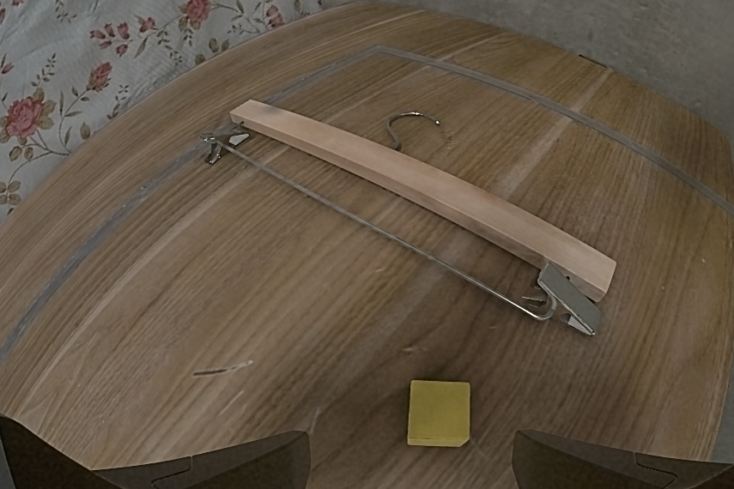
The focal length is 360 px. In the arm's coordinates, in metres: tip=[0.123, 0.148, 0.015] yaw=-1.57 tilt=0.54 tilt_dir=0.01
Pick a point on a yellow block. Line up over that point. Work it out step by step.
Yellow block: at (441, 426)
Going straight down, the gripper lands at: (409, 470)
Error right in the image ≈ 0.013 m
Error up in the image ≈ 0.017 m
Image right, in the arm's axes = (cos(yaw), sin(yaw)) = (cos(-1.57), sin(-1.57)) = (0.001, -1.000)
Image up, in the arm's axes = (-sin(yaw), cos(yaw)) = (1.000, 0.001)
Move = error right * image right + error up * image up = 0.013 * (0.001, -1.000) + 0.017 * (1.000, 0.001) = (0.017, -0.013) m
New position = tip + move = (0.123, 0.148) + (0.017, -0.013) = (0.140, 0.135) m
Distance to move = sqrt(0.017^2 + (-0.013)^2) = 0.021 m
Lined up before moving (within 0.02 m)? 0.021 >= 0.02, so no
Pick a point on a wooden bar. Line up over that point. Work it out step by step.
Wooden bar: at (491, 220)
Going straight down, the gripper lands at: (409, 470)
Error right in the image ≈ 0.051 m
Error up in the image ≈ 0.138 m
Image right, in the arm's axes = (cos(yaw), sin(yaw)) = (cos(-1.57), sin(-1.57)) = (0.001, -1.000)
Image up, in the arm's axes = (-sin(yaw), cos(yaw)) = (1.000, 0.001)
Move = error right * image right + error up * image up = 0.051 * (0.001, -1.000) + 0.138 * (1.000, 0.001) = (0.138, -0.051) m
New position = tip + move = (0.123, 0.148) + (0.138, -0.051) = (0.261, 0.097) m
Distance to move = sqrt(0.138^2 + (-0.051)^2) = 0.147 m
Lined up before moving (within 0.02 m)? 0.147 >= 0.02, so no
